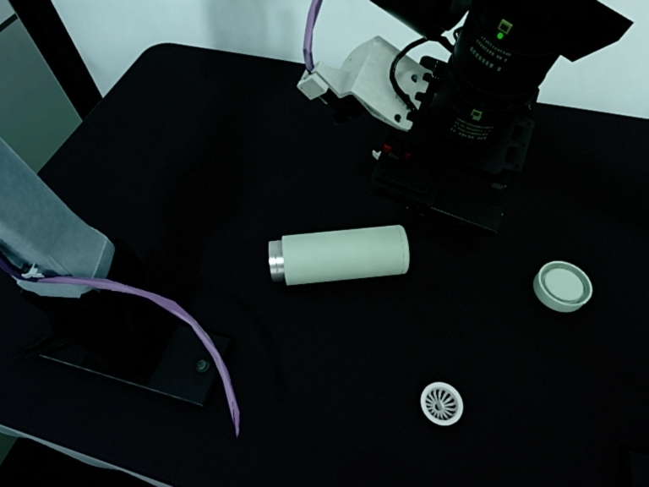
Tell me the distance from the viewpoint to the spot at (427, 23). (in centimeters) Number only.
24.5
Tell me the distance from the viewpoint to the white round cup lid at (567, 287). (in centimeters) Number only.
50.9
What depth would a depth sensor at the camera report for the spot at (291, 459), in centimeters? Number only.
42.7
